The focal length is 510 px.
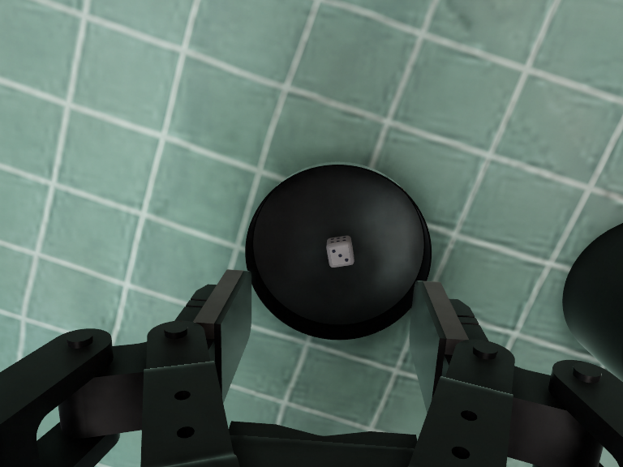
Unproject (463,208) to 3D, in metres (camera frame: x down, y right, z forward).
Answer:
(-0.011, 0.070, 0.235)

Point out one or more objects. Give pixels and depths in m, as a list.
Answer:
- black round tray [307,291]: 0.248 m
- small white die [339,257]: 0.230 m

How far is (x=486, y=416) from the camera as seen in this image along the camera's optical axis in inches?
3.11

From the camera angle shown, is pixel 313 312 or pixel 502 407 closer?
pixel 502 407

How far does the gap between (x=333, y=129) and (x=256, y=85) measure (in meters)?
0.039

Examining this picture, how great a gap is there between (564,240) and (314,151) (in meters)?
0.123

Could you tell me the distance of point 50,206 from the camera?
0.247m

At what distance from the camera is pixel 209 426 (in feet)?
0.244

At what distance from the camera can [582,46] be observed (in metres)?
0.211

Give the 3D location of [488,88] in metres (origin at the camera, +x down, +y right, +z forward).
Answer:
(-0.062, 0.076, 0.218)

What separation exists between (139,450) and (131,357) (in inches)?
8.26

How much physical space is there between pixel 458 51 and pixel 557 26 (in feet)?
0.132

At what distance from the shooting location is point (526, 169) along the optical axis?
0.746 ft

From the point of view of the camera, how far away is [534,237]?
0.236m

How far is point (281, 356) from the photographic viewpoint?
0.264m

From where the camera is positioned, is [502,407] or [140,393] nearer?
[502,407]

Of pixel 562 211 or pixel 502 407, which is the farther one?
pixel 562 211

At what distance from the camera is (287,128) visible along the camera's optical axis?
229 millimetres
